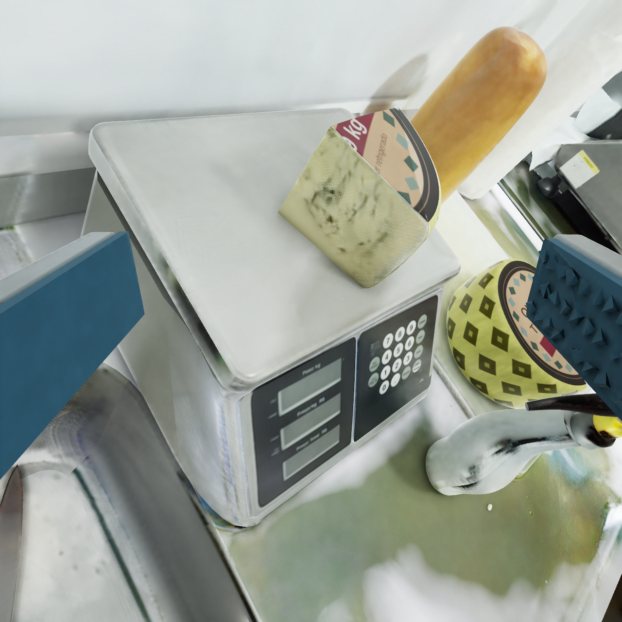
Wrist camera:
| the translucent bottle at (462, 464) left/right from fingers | Right: 5.6 inches. |
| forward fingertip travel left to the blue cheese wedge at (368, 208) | 8.9 inches. |
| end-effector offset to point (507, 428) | Right: 7.0 inches, then down: 9.9 inches, then forward: 9.5 inches. |
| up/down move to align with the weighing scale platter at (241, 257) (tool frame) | Down: 2.8 inches. |
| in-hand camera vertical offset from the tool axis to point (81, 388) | Down: 9.1 inches. |
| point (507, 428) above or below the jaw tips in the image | Below. |
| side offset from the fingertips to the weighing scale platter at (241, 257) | Left: 2.6 inches. |
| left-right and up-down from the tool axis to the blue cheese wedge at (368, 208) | Right: 1.1 inches, then down: 1.4 inches. |
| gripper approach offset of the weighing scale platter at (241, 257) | 8.4 inches. |
